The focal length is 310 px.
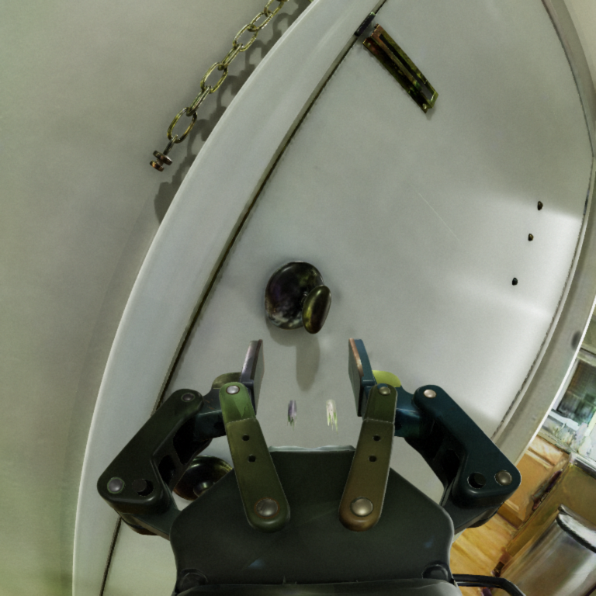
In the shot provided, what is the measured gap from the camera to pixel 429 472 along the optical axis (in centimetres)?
54.3

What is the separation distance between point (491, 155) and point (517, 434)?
0.877 metres

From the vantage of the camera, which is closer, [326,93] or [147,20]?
[147,20]

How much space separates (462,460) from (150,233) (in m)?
0.200

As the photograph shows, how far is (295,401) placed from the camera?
9.3 cm

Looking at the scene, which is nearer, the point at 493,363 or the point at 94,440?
the point at 94,440

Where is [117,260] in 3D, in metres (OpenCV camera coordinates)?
(-0.114, -0.024, 0.170)

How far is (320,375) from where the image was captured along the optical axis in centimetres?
28.4

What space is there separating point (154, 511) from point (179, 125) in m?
0.197

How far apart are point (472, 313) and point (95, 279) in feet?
1.466

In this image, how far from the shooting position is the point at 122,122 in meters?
0.144

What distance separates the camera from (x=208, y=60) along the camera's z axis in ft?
0.500

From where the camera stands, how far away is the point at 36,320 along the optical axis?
0.498ft

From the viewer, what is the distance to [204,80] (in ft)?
0.472

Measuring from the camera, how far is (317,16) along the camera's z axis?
15.7 cm

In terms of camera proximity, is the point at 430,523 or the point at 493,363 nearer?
the point at 430,523

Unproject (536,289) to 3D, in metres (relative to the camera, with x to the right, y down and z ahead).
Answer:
(0.527, -0.018, 0.536)
